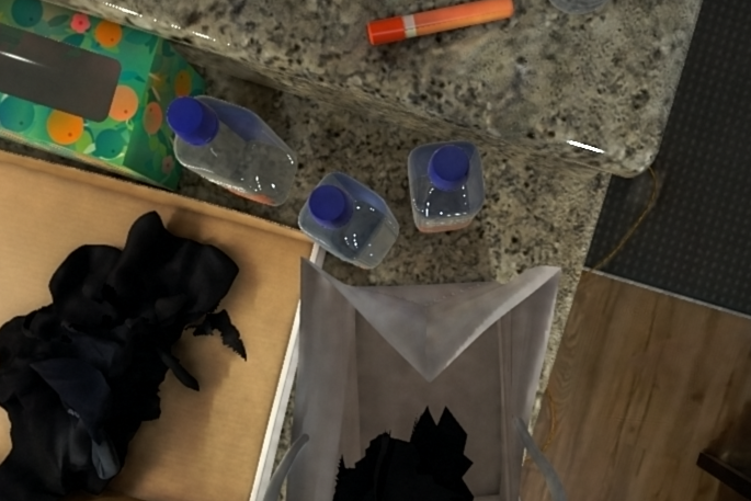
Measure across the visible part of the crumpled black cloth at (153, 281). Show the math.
Real size ≈ 17.3 cm
Endpoints: (55, 271), (230, 289)
Size in pixels = √((230 − 55)² + (289 − 271)²) = 176 px
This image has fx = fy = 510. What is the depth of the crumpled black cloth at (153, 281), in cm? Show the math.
Depth = focal length × real size / size in pixels = 510 × 17.3 / 176 = 50.1 cm
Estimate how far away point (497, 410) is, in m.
0.547
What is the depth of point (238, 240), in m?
0.537
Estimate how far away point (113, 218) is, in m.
0.535
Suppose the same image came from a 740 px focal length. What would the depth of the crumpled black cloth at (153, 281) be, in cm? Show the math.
Depth = focal length × real size / size in pixels = 740 × 17.3 / 176 = 72.7 cm
